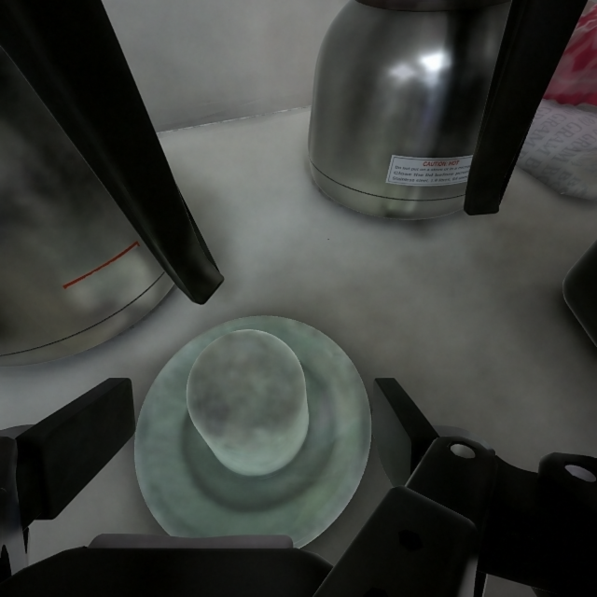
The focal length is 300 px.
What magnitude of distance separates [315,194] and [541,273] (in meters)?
0.18

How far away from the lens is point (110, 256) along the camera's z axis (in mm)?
142

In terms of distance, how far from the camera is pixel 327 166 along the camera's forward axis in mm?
237

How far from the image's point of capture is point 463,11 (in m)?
0.16

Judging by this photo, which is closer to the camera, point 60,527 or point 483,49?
point 60,527

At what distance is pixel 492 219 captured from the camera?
0.812ft

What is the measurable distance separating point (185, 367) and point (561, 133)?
379mm

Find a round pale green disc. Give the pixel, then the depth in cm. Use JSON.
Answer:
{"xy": [295, 413], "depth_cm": 10.0}

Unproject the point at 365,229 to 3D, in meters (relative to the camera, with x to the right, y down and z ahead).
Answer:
(0.054, -0.055, 0.240)

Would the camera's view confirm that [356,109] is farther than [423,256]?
No

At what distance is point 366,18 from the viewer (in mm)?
180

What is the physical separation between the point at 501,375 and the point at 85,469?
186 millimetres

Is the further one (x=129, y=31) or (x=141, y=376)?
(x=129, y=31)

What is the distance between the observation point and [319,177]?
0.26 metres

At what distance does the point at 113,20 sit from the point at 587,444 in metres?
0.47

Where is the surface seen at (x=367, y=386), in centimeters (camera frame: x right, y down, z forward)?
(3.7, 4.7, 15.7)

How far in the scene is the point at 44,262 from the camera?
0.404 ft

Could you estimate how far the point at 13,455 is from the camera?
6.0 cm
